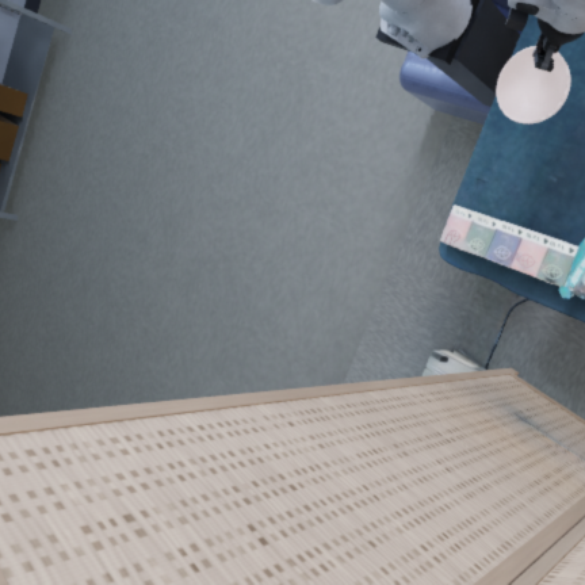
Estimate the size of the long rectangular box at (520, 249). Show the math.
True size ≈ 26.7 cm
Opposite edges: (445, 225), (571, 266)
Size in pixels = sqrt((571 - 445)^2 + (266 - 225)^2) = 133 px
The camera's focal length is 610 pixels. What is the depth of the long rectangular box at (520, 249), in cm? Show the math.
Depth = focal length * true size / size in pixels = 610 * 26.7 / 133 = 122.5 cm
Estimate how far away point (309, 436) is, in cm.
98.1
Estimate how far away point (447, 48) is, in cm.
129.8
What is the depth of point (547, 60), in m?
0.908
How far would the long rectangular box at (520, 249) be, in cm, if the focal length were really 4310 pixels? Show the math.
Depth = focal length * true size / size in pixels = 4310 * 26.7 / 133 = 865.2 cm
